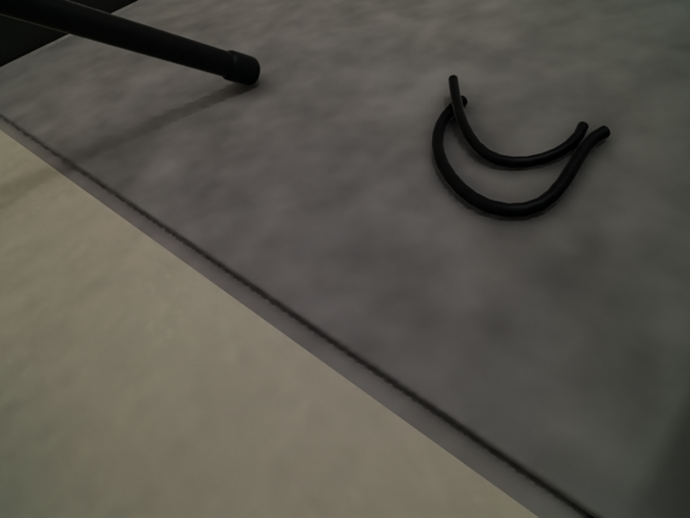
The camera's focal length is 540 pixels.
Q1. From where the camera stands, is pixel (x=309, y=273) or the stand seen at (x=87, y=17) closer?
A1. pixel (x=309, y=273)

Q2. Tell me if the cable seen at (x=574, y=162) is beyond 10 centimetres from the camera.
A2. yes

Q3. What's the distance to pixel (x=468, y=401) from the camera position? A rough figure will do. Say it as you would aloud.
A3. nineteen centimetres

